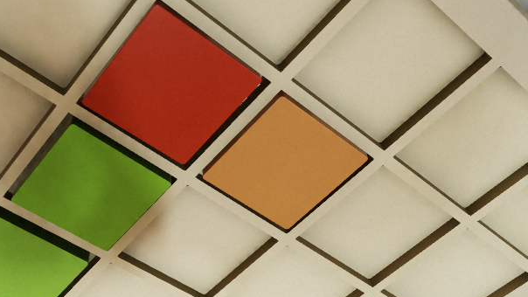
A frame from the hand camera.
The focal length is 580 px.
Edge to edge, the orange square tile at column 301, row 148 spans 2.5 centimetres.
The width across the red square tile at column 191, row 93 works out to 2.5 centimetres.
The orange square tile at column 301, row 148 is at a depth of 11.9 centimetres.
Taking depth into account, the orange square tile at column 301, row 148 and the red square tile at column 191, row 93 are 2.6 centimetres apart.
